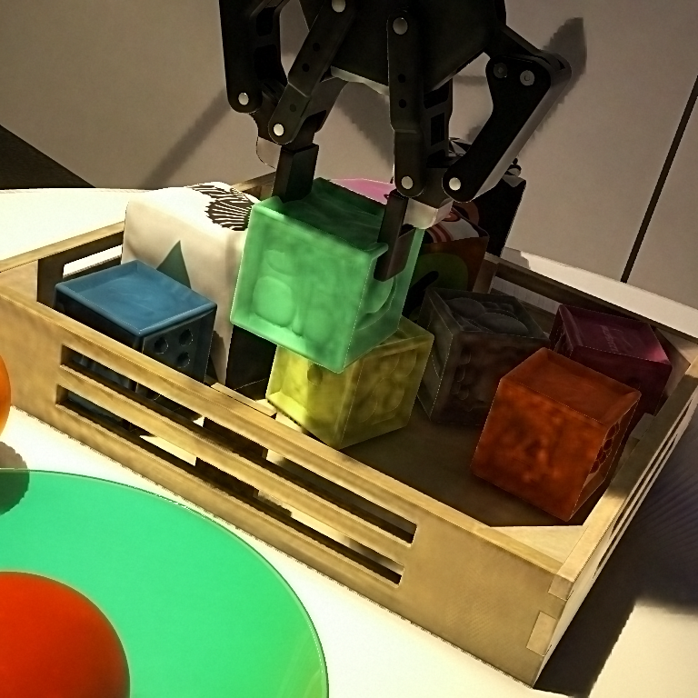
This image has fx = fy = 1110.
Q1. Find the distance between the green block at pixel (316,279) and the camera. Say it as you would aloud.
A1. Forty-three centimetres.

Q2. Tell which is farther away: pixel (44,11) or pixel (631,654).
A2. Pixel (44,11).

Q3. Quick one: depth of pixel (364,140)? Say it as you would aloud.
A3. One hundred forty-three centimetres.

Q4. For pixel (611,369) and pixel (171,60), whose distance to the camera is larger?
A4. Pixel (171,60).

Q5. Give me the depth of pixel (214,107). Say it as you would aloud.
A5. One hundred sixty-two centimetres.

